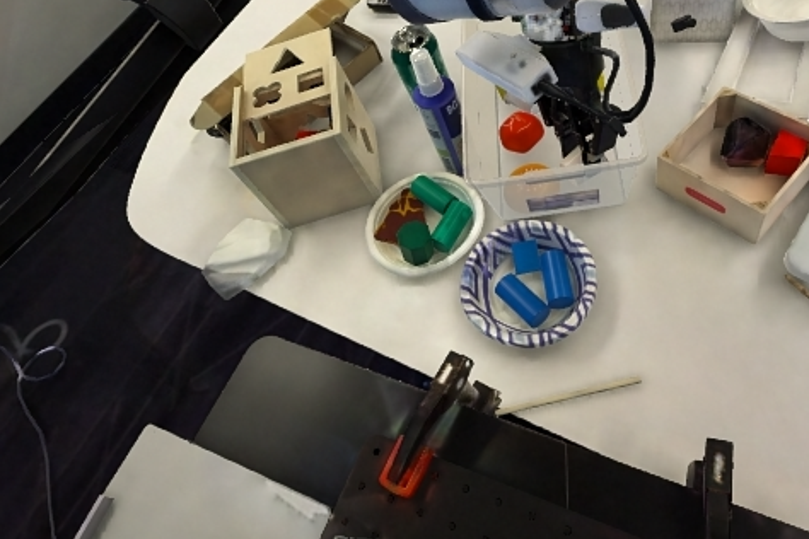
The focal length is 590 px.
Side to side, the width of the wooden shape sorter box at [299, 183] is about 19.1 centimetres.
